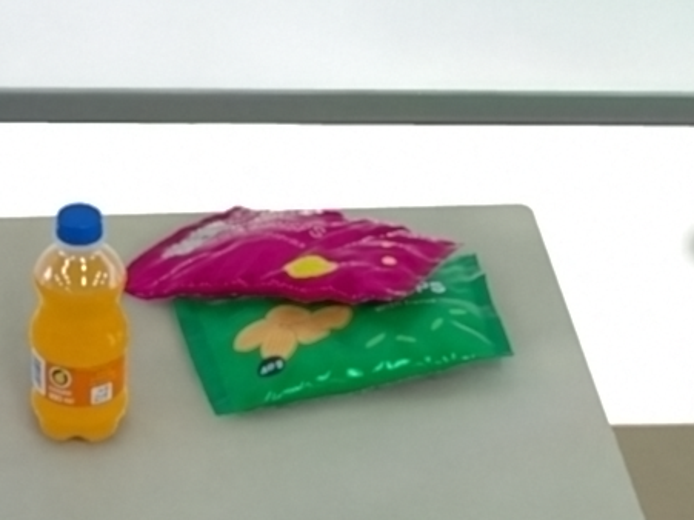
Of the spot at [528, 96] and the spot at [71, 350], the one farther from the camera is the spot at [528, 96].
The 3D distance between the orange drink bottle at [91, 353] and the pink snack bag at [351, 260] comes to 0.22 metres.
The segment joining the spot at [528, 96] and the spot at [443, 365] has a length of 0.39 metres.
